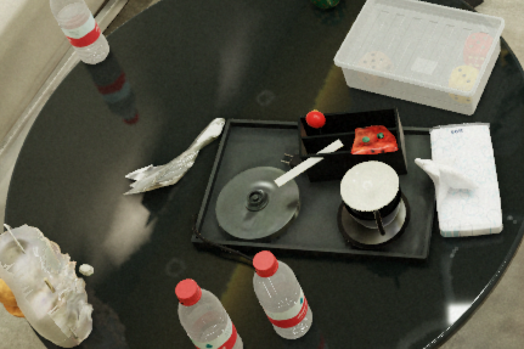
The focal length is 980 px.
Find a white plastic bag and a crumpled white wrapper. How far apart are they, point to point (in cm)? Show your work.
White plastic bag: pixel (49, 298), depth: about 143.8 cm
Crumpled white wrapper: pixel (178, 169), depth: about 171.8 cm
Difference across the image: about 20.1 cm
Depth difference = 171.8 - 143.8 = 28.0 cm
Total distance = sqrt(difference across the image^2 + depth difference^2) = sqrt(20.1^2 + 28.0^2) = 34.5 cm
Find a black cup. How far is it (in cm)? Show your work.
Pixel: (372, 206)
Edge pixels: (344, 176), (398, 209)
Size in pixels = sqrt((398 - 344)^2 + (209 - 176)^2) = 63 px
Actual size: about 9.9 cm
Depth = focal length * actual size / size in pixels = 980 * 9.9 / 63 = 154.0 cm
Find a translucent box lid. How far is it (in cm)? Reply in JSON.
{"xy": [455, 46], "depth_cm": 174.2}
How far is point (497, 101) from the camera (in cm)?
172.5
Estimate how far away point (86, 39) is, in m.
1.862
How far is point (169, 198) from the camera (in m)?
1.689
